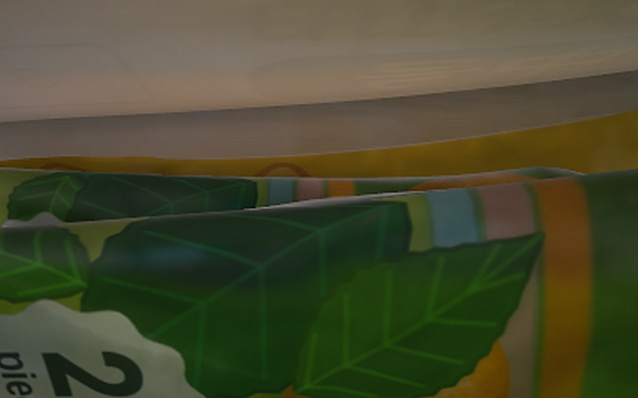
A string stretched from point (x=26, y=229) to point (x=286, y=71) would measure 58mm.
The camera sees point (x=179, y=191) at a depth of 64mm.
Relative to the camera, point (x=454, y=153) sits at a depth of 87mm.
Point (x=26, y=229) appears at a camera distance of 36mm.
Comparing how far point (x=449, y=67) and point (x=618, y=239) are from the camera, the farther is point (x=449, y=67).
